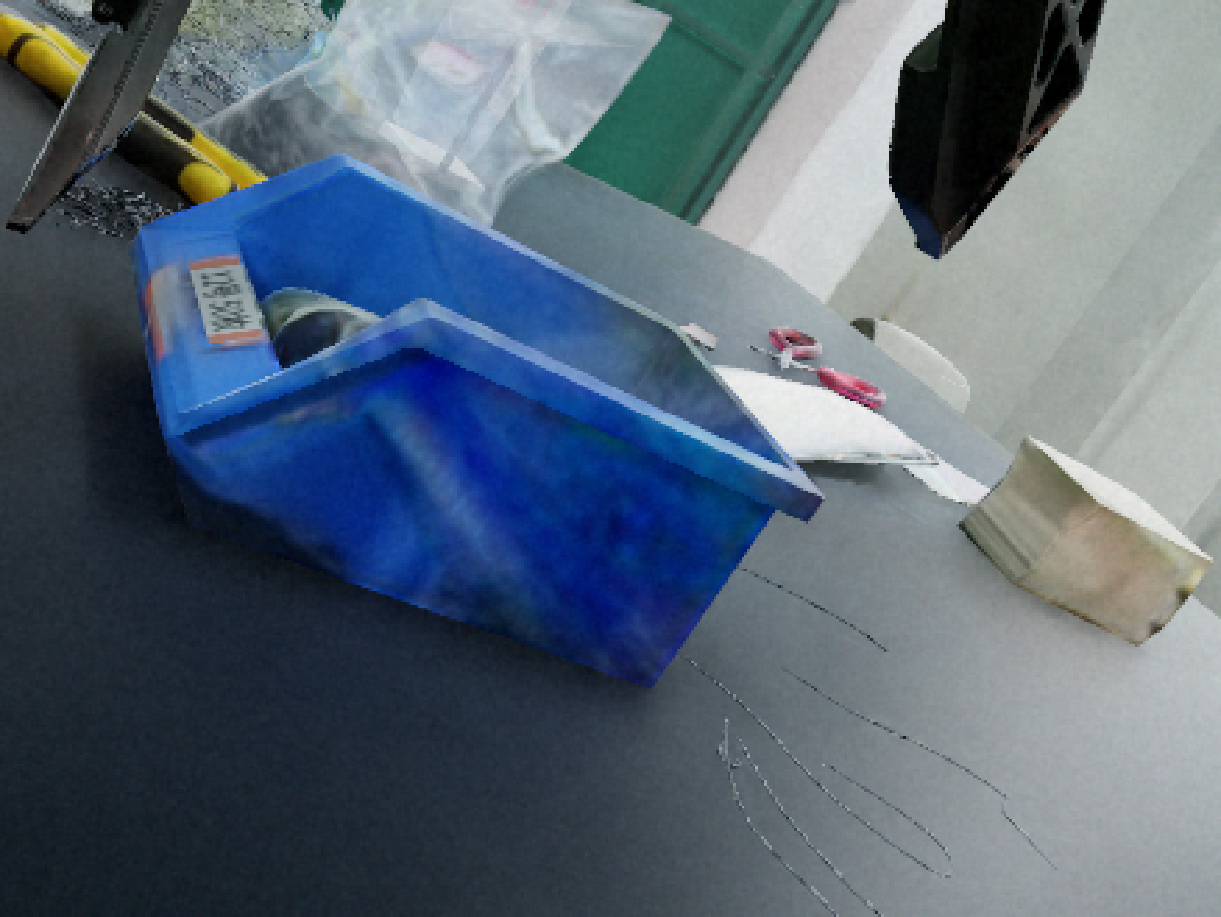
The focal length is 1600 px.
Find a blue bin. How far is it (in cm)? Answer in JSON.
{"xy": [377, 450], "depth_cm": 42.1}
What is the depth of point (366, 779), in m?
0.36
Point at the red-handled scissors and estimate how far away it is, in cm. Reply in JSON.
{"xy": [826, 374], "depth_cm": 115.3}
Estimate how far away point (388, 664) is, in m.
0.41
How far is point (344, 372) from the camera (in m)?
0.41
